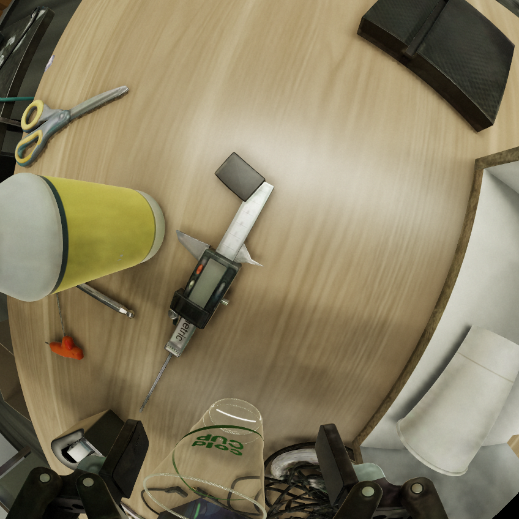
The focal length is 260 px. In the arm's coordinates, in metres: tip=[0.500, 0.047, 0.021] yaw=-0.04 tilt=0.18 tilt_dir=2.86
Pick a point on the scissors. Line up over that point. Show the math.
Scissors: at (57, 116)
Where the gripper would land: (256, 337)
Error right in the picture ~ -0.227 m
Error up in the picture ~ 0.224 m
Picture right, in the arm's axes = (cos(yaw), sin(yaw)) = (cos(-0.04), sin(-0.04)) = (0.999, -0.040)
Picture up, in the arm's axes = (-sin(yaw), cos(yaw)) = (0.040, 0.999)
Move = error right * picture right + error up * picture up = -0.227 * (0.999, -0.040) + 0.224 * (0.040, 0.999) = (-0.218, 0.233) m
Target = tip + move = (0.500, 0.047) + (-0.218, 0.233) = (0.282, 0.280) m
Distance to move = sqrt((-0.218)**2 + 0.233**2) = 0.319 m
Lined up already (within 0.02 m)? 0.319 >= 0.02, so no
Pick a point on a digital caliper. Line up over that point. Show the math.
Digital caliper: at (204, 275)
Where the gripper would land: (256, 337)
Error right in the picture ~ -0.040 m
Error up in the picture ~ 0.057 m
Picture right, in the arm's axes = (cos(yaw), sin(yaw)) = (cos(-0.04), sin(-0.04)) = (0.999, -0.040)
Picture up, in the arm's axes = (-sin(yaw), cos(yaw)) = (0.040, 0.999)
Move = error right * picture right + error up * picture up = -0.040 * (0.999, -0.040) + 0.057 * (0.040, 0.999) = (-0.038, 0.059) m
Target = tip + move = (0.500, 0.047) + (-0.038, 0.059) = (0.462, 0.106) m
Distance to move = sqrt((-0.038)**2 + 0.059**2) = 0.070 m
Lined up already (within 0.02 m)? 0.070 >= 0.02, so no
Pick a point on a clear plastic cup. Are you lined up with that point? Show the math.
Clear plastic cup: at (204, 461)
Where the gripper would land: (256, 337)
Error right in the picture ~ -0.023 m
Error up in the picture ~ -0.058 m
Picture right, in the arm's axes = (cos(yaw), sin(yaw)) = (cos(-0.04), sin(-0.04)) = (0.999, -0.040)
Picture up, in the arm's axes = (-sin(yaw), cos(yaw)) = (0.040, 0.999)
Move = error right * picture right + error up * picture up = -0.023 * (0.999, -0.040) + (-0.058) * (0.040, 0.999) = (-0.025, -0.057) m
Target = tip + move = (0.500, 0.047) + (-0.025, -0.057) = (0.475, -0.010) m
Distance to move = sqrt((-0.025)**2 + (-0.057)**2) = 0.062 m
Lined up (within 0.02 m)? 0.062 >= 0.02, so no
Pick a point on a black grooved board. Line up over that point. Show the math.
Black grooved board: at (445, 35)
Where the gripper would land: (256, 337)
Error right in the picture ~ 0.179 m
Error up in the picture ~ 0.277 m
Picture right, in the arm's axes = (cos(yaw), sin(yaw)) = (cos(-0.04), sin(-0.04)) = (0.999, -0.040)
Picture up, in the arm's axes = (-sin(yaw), cos(yaw)) = (0.040, 0.999)
Move = error right * picture right + error up * picture up = 0.179 * (0.999, -0.040) + 0.277 * (0.040, 0.999) = (0.190, 0.270) m
Target = tip + move = (0.500, 0.047) + (0.190, 0.270) = (0.690, 0.317) m
Distance to move = sqrt(0.190**2 + 0.270**2) = 0.330 m
Lined up already (within 0.02 m)? 0.330 >= 0.02, so no
